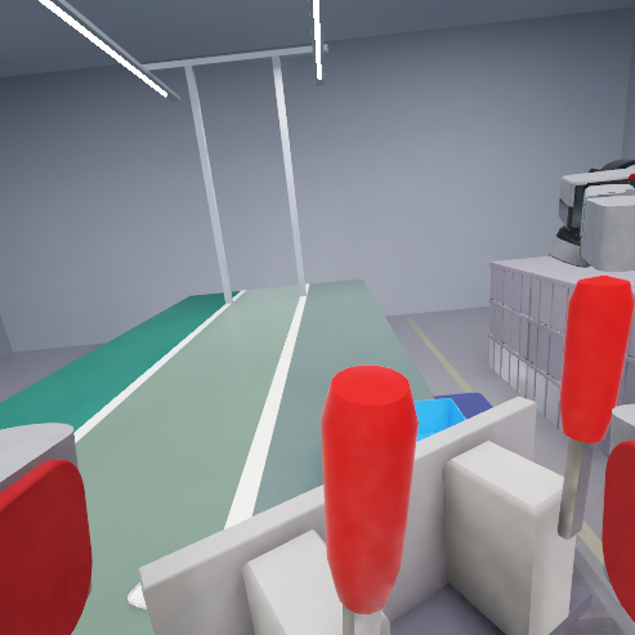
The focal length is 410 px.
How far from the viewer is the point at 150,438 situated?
38.38 inches

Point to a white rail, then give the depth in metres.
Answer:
[250, 477], 0.771 metres

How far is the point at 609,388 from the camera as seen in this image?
0.129 m

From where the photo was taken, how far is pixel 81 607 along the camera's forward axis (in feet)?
0.239

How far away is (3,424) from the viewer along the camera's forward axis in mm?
1154

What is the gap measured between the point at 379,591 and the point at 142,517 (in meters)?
0.748

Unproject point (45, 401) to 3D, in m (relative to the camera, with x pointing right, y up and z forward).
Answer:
(-0.854, -0.271, 1.297)

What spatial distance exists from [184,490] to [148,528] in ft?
0.332

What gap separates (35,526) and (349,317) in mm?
1914

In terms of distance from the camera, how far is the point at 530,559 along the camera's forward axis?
0.505ft

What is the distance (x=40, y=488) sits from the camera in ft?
0.209

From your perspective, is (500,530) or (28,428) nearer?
(28,428)

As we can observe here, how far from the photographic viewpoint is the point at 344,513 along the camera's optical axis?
0.242 ft

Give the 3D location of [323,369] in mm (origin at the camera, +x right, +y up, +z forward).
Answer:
(21, -173, 1313)

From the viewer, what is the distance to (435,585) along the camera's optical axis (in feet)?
0.662

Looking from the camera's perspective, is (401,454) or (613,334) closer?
(401,454)

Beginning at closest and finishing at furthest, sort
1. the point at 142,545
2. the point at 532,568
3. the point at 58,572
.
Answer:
the point at 58,572
the point at 532,568
the point at 142,545

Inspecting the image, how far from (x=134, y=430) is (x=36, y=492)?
108.0 centimetres
